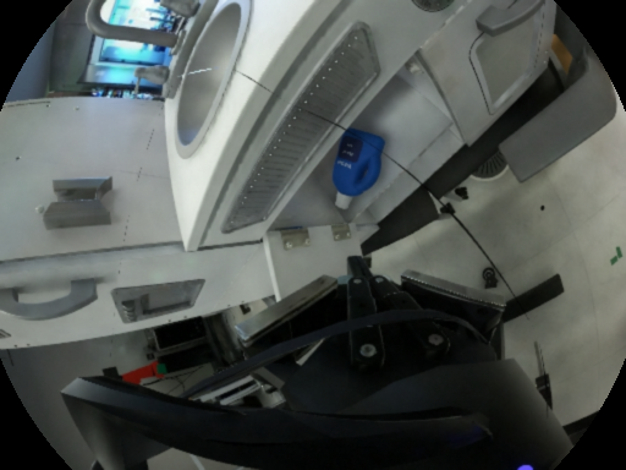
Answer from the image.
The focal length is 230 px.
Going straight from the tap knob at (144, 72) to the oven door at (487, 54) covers 0.40 m.
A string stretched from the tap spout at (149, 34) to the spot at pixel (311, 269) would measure 0.37 m.
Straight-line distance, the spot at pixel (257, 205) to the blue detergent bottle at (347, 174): 0.19 m.
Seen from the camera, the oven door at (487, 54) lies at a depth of 0.14 m.
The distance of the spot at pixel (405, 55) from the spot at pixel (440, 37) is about 0.04 m.
